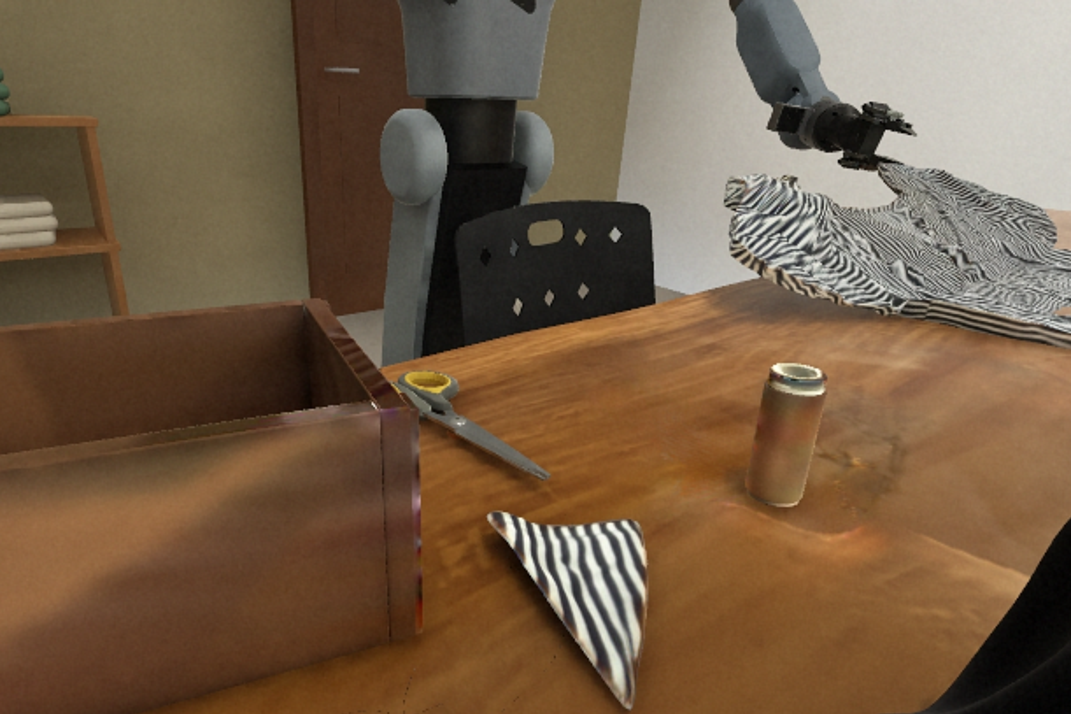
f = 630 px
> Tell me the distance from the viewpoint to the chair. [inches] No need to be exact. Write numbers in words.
thirty-seven inches
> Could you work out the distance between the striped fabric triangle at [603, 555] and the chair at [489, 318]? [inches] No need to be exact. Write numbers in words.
twenty-eight inches
